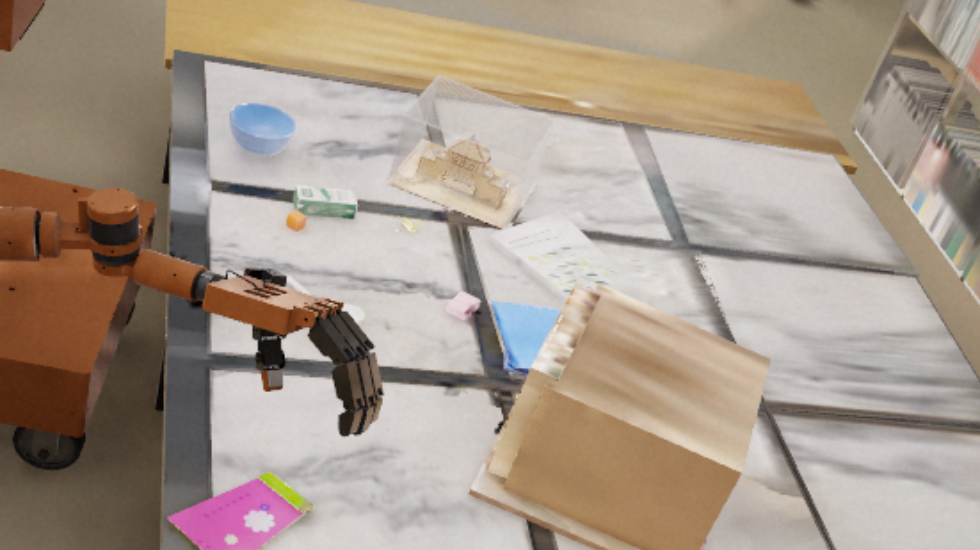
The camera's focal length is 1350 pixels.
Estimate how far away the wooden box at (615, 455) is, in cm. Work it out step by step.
Physical span ≈ 45.4 cm
Edges: (578, 542), (677, 317)
Apparent span = sqrt((677 - 578)^2 + (542 - 317)^2) = 246 px
Depth = focal length * physical span / apparent span = 1350 * 45.4 / 246 = 249.1 cm
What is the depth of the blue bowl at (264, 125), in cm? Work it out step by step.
Physical span ≈ 15.4 cm
Edges: (231, 129), (297, 129)
Apparent span = 297 - 231 = 66 px
Depth = focal length * physical span / apparent span = 1350 * 15.4 / 66 = 315.0 cm
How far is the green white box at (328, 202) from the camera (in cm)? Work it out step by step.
Physical span ≈ 13.6 cm
Edges: (293, 199), (357, 205)
Apparent span = sqrt((357 - 293)^2 + (205 - 199)^2) = 64 px
Depth = focal length * physical span / apparent span = 1350 * 13.6 / 64 = 286.9 cm
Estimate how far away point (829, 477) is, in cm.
269.4
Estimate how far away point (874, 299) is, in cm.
331.9
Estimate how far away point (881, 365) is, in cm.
308.6
